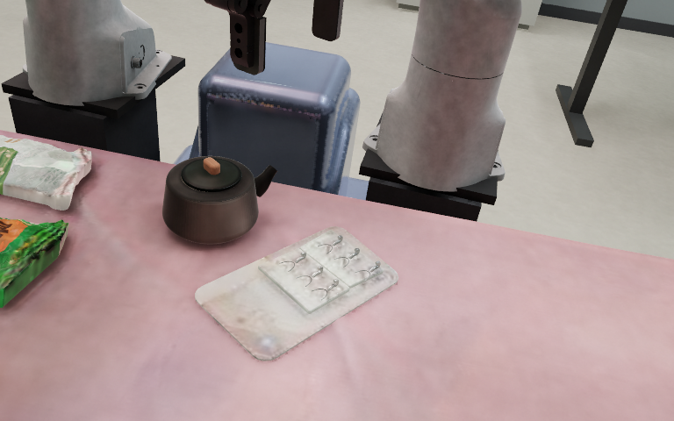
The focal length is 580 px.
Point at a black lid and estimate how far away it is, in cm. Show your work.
Pixel: (205, 168)
Opposite edges: (180, 174), (241, 174)
Span in pixels = 241 - 180 = 61 px
Physical span: about 6.0 cm
Depth = focal length * physical span / span in pixels = 580 * 6.0 / 61 = 57.0 cm
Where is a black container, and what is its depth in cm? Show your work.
Pixel: (226, 225)
Opposite edges: (164, 192), (257, 208)
Span in pixels = sqrt((257 - 164)^2 + (208 - 192)^2) = 94 px
Physical span: about 9.4 cm
Depth = focal length * physical span / span in pixels = 580 * 9.4 / 94 = 58.0 cm
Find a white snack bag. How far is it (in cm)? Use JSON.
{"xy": [39, 174], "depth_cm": 61.2}
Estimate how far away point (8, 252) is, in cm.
50.6
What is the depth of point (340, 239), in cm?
60.2
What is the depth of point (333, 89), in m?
0.870
